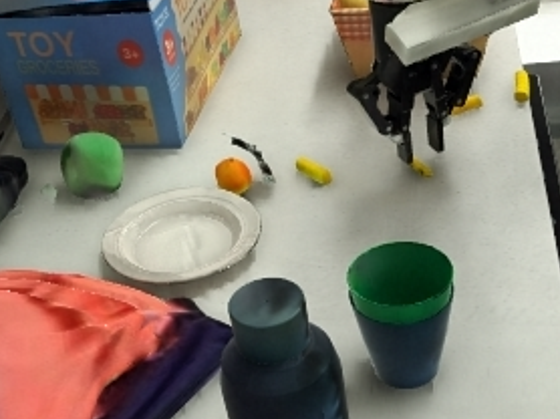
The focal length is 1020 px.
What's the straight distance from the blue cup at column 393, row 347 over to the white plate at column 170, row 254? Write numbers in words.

Three hundred one millimetres.

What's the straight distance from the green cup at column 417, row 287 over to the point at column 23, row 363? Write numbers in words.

Three hundred twenty-five millimetres.

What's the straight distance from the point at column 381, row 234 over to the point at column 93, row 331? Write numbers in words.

Two hundred ninety-two millimetres.

